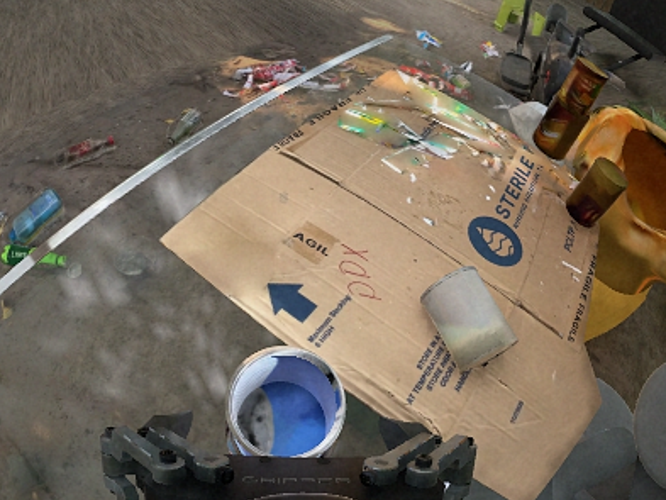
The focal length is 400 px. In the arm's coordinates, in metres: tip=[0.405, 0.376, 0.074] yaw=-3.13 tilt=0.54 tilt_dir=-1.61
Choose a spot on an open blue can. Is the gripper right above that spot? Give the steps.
Open blue can: pixel (295, 395)
Where the gripper would land: (280, 430)
Offset right in the picture ≈ 0.009 m
Offset up in the picture ≈ 0.026 m
Picture right, in the arm's axes = (cos(yaw), sin(yaw)) = (cos(-3.13), sin(-3.13)) = (-1.000, -0.012)
Picture up, in the arm's axes = (-sin(yaw), cos(yaw)) = (0.012, -1.000)
Move = offset right * picture right + offset up * picture up = 0.009 * (-1.000, -0.012) + 0.026 * (0.012, -1.000) = (-0.009, -0.026) m
Target = tip + move = (0.405, 0.376) + (-0.009, -0.026) = (0.396, 0.350) m
Distance to move = sqrt((-0.009)^2 + (-0.026)^2) = 0.028 m
Lined up (within 0.02 m)? 0.028 >= 0.02, so no
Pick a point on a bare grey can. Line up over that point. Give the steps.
Bare grey can: pixel (455, 321)
Where the gripper would land: (280, 430)
Offset right in the picture ≈ 0.177 m
Offset up in the picture ≈ 0.120 m
Picture right, in the arm's axes = (cos(yaw), sin(yaw)) = (cos(-3.13), sin(-3.13)) = (-1.000, -0.012)
Picture up, in the arm's axes = (-sin(yaw), cos(yaw)) = (0.012, -1.000)
Move = offset right * picture right + offset up * picture up = 0.177 * (-1.000, -0.012) + 0.120 * (0.012, -1.000) = (-0.176, -0.122) m
Target = tip + move = (0.405, 0.376) + (-0.176, -0.122) = (0.229, 0.254) m
Distance to move = sqrt((-0.176)^2 + (-0.122)^2) = 0.214 m
Lined up already (within 0.02 m)? 0.214 >= 0.02, so no
